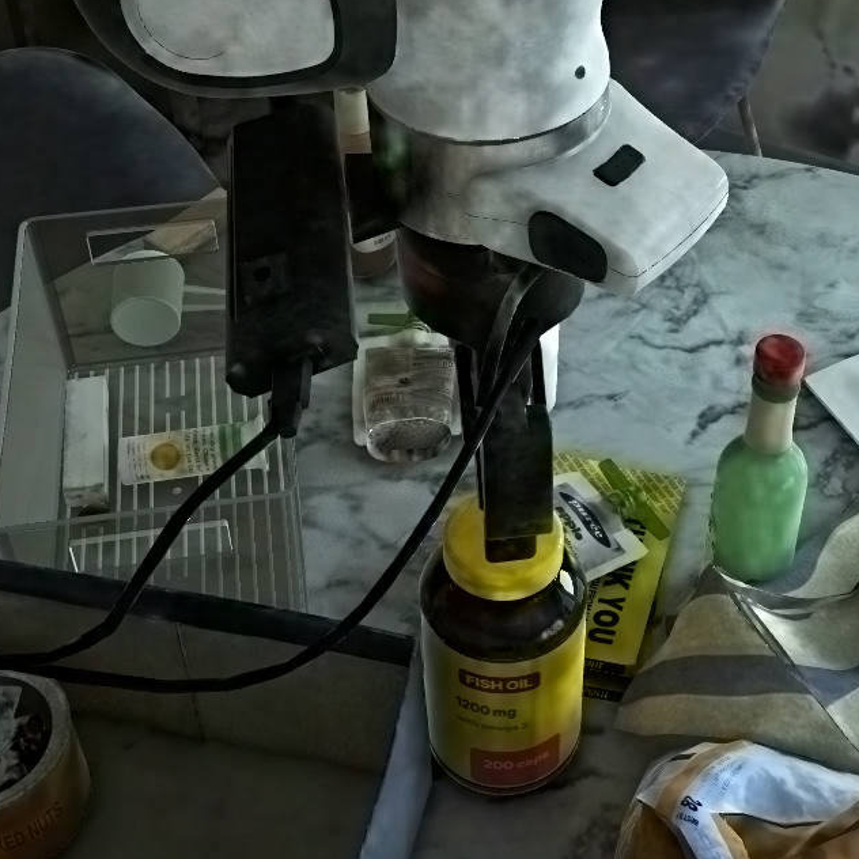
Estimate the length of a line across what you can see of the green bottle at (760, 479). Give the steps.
Physical size ~ 4.8 cm
Opposite edges: (715, 471), (805, 487)
Size in the image = sqrt((805 - 715)**2 + (487 - 471)**2) = 91 px
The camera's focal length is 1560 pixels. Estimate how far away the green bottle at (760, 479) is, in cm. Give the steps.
Depth = focal length * physical size / size in the image = 1560 * 4.8 / 91 = 82.3 cm
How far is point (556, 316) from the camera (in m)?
0.597
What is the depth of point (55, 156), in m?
1.691
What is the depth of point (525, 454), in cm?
58.4
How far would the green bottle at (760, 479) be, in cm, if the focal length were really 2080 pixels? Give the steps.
Depth = focal length * physical size / size in the image = 2080 * 4.8 / 91 = 109.7 cm
